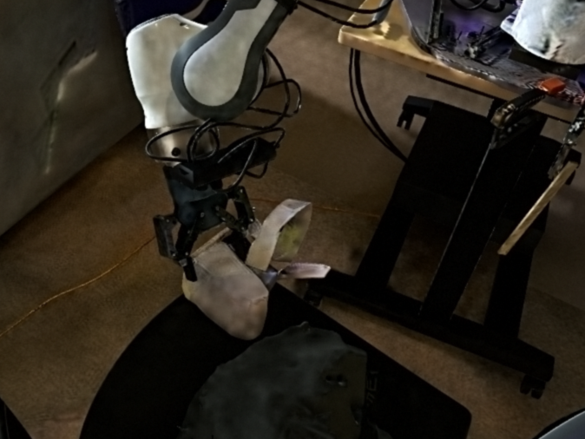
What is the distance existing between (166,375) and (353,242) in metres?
1.019

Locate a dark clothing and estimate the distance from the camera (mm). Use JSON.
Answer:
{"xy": [286, 395], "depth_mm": 810}

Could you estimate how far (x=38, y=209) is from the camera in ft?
5.855

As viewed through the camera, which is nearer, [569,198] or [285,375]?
[285,375]

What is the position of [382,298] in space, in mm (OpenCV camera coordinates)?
(212, 188, 1571)

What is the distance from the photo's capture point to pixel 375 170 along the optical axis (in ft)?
6.956

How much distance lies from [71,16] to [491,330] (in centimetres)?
113.0

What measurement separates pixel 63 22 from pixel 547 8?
0.884 m

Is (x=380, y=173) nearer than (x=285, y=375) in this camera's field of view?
No

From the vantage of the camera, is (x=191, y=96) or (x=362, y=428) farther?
(x=362, y=428)

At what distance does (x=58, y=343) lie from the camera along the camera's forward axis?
148.7 centimetres

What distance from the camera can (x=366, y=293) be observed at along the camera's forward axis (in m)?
1.576

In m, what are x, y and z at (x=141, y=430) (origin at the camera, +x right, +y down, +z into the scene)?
(-0.194, 0.271, 0.850)

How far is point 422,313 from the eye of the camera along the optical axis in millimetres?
1533

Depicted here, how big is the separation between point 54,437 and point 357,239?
3.074 feet

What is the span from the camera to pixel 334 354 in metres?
0.856

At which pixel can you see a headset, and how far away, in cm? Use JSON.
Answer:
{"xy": [234, 300], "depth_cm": 93.2}

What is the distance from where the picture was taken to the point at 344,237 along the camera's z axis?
6.144 feet

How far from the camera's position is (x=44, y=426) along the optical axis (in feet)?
4.393
